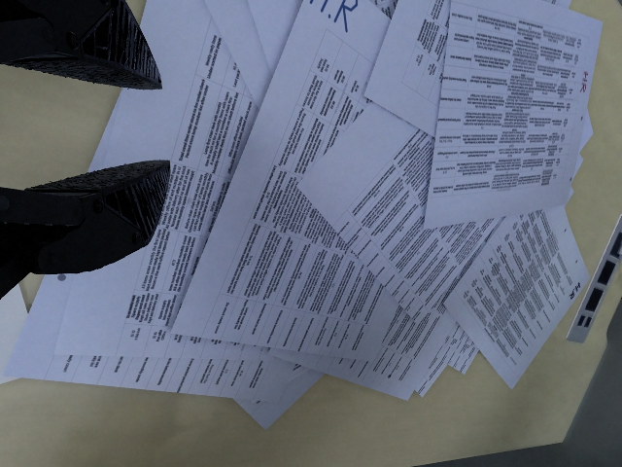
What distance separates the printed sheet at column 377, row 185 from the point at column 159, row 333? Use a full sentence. The printed sheet at column 377, row 185 and the point at column 159, row 333 are 20.4 cm apart.
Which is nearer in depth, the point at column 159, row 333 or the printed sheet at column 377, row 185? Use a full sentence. Of the point at column 159, row 333 and the printed sheet at column 377, row 185, the one in front from the camera's view is the point at column 159, row 333.
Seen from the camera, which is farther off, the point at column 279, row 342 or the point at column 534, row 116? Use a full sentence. Between the point at column 534, row 116 and the point at column 279, row 342, the one that lies farther from the camera is the point at column 534, row 116.
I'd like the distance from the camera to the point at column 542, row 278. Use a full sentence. The camera sees the point at column 542, row 278 at a depth of 54.4 cm.
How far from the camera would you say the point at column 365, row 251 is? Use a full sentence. The distance between the lens and the point at column 365, row 251 is 35.5 cm.
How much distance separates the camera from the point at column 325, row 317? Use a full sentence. The distance between the lens and the point at column 325, row 317 is 35.5 cm.
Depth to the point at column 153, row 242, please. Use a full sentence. The camera sees the point at column 153, row 242 at a depth of 27.1 cm.
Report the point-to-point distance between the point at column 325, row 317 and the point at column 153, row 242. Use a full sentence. The segment joining the point at column 325, row 317 and the point at column 153, row 242 has a length of 15.9 cm.
